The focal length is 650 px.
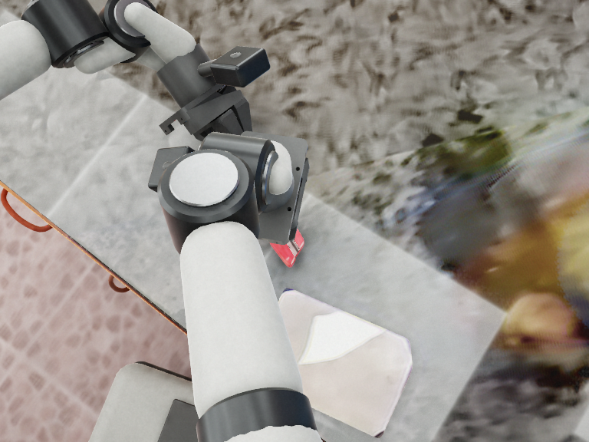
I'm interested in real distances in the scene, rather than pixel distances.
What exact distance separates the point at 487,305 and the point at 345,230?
0.167 meters

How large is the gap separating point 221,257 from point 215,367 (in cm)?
7.0

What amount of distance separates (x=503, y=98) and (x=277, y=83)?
0.262m

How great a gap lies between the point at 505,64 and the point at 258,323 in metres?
0.528

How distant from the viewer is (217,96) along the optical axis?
0.673m

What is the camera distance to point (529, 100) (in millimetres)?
735

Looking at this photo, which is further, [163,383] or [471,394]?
[163,383]

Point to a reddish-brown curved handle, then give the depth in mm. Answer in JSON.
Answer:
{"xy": [34, 227], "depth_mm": 899}

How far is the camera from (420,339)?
2.168ft

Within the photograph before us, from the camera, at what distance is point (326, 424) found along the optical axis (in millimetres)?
643

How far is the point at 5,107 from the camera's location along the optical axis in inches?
31.60

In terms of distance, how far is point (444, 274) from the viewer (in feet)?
2.231

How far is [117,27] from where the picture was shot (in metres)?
0.632

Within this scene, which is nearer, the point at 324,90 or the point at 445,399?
the point at 445,399

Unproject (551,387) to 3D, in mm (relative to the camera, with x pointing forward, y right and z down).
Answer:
(633, 251, 163)

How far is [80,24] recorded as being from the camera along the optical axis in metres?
0.605

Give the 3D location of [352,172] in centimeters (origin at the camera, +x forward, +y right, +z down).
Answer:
(72.8, 6.5, -5.5)

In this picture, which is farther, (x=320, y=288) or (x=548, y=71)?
(x=548, y=71)
